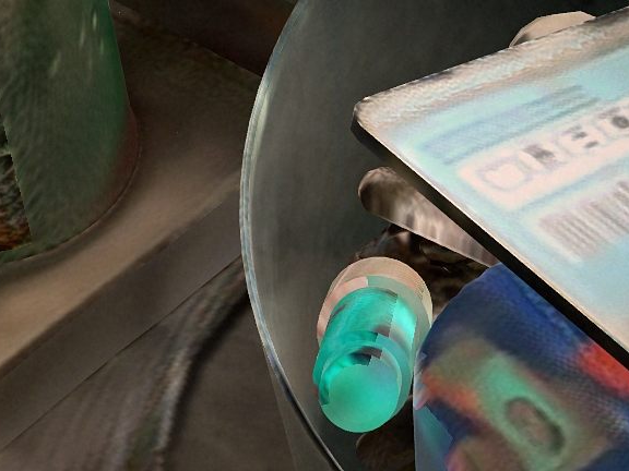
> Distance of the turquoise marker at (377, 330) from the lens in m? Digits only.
0.542
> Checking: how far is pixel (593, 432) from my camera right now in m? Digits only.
0.558
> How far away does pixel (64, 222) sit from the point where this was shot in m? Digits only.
0.673
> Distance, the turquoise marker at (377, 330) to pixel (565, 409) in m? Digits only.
0.043
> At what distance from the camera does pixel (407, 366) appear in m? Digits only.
0.540
